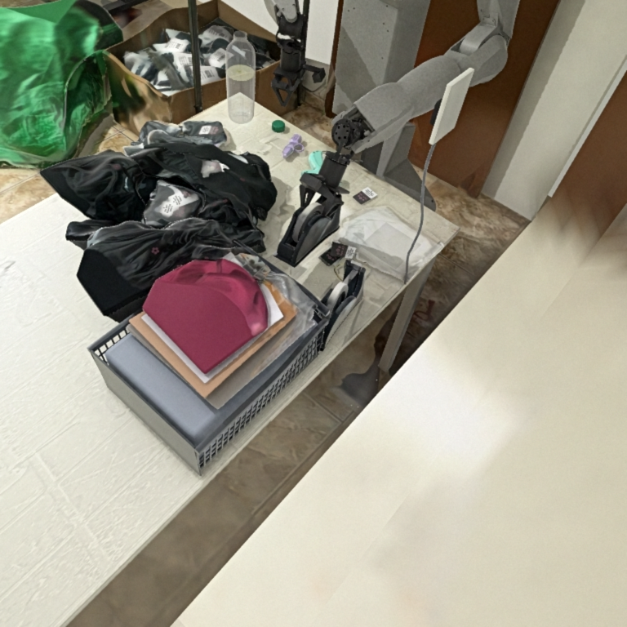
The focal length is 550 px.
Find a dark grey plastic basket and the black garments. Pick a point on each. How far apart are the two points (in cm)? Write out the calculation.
Dark grey plastic basket: at (113, 382), depth: about 109.7 cm
Black garments: at (108, 270), depth: about 112.8 cm
Gap in the image plane: about 22.8 cm
Depth gap = 112.8 - 109.7 = 3.1 cm
Straight-line distance = sqrt(gap in the image plane^2 + depth gap^2) = sqrt(22.8^2 + 3.1^2) = 23.0 cm
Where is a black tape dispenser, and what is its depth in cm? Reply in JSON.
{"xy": [291, 246], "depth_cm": 131.5}
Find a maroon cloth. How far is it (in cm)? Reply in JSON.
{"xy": [210, 311], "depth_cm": 104.5}
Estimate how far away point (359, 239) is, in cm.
148.7
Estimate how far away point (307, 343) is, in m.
1.12
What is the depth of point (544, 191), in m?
2.59
